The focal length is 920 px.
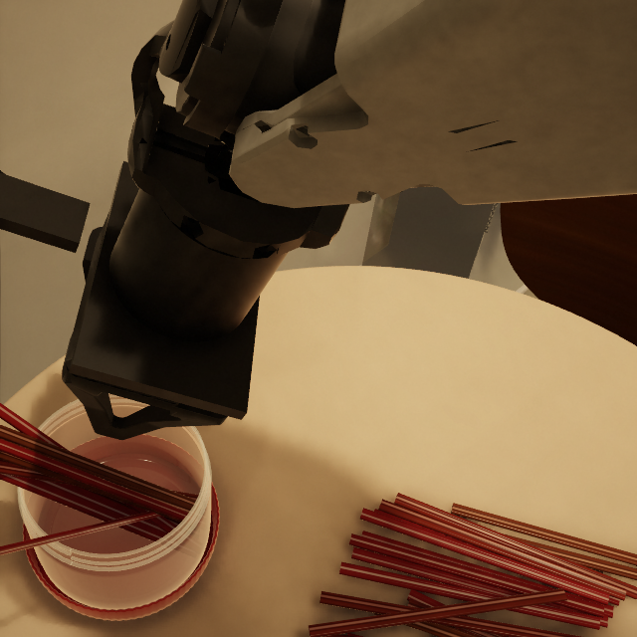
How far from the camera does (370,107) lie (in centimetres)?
21.5

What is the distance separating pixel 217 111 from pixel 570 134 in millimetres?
95

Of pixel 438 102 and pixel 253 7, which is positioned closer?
pixel 438 102

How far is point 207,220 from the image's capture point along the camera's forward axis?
0.293 m

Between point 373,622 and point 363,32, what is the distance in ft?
1.001

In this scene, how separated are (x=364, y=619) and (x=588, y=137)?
0.286 m

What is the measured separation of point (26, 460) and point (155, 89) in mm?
175

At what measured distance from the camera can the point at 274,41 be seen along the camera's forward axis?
0.240 metres

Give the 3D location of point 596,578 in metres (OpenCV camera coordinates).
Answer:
(0.137, 0.128, 0.456)

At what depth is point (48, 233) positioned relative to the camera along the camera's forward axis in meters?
0.326

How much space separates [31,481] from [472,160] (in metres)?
0.254

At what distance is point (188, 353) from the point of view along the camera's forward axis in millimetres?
342

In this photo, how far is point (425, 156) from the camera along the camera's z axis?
23.0 cm

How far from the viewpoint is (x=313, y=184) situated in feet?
0.830

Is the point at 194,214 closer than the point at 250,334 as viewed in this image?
Yes

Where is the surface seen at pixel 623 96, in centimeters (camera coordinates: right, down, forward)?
(6.5, -4.7, 19.6)

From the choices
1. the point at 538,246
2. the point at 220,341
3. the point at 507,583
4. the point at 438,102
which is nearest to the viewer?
the point at 438,102

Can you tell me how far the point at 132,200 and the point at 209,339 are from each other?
69 mm

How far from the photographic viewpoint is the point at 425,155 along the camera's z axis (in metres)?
0.230

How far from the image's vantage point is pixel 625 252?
32.58 inches

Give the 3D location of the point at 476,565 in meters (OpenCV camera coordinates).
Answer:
(0.078, 0.122, 0.456)

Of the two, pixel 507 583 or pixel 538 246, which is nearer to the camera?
pixel 507 583

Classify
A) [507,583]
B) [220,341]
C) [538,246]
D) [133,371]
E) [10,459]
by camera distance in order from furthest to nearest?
[538,246], [507,583], [10,459], [220,341], [133,371]
